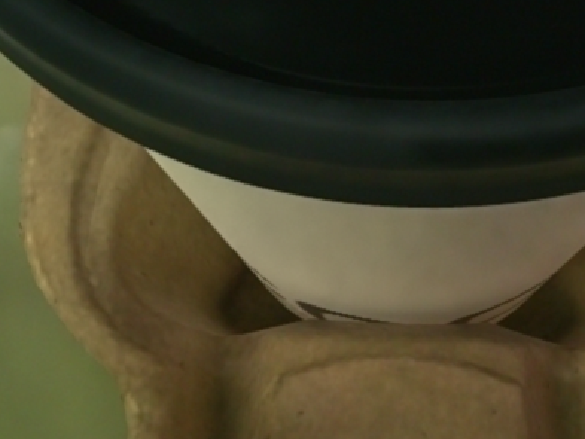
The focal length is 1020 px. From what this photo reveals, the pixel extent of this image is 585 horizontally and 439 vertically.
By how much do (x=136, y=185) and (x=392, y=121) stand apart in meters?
0.092

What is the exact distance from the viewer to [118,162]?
146mm

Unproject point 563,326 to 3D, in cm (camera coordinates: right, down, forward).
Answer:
(4.6, 1.8, 16.9)

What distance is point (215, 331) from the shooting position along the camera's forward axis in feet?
0.526

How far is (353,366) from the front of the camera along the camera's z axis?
129mm

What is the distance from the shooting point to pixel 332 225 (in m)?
0.091

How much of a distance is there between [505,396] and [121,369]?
0.050 meters

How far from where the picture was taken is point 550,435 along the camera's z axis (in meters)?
0.133

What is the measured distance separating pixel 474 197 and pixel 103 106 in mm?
26

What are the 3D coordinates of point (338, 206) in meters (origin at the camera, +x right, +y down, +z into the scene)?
(0.004, -0.001, 0.084)

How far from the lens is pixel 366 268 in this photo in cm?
10.7

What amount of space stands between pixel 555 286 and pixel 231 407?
0.210 feet

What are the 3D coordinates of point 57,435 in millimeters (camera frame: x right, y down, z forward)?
(-40, 37, 174)

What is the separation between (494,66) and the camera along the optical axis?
0.068m

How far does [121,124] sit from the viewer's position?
71mm

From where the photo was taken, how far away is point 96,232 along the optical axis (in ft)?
0.466
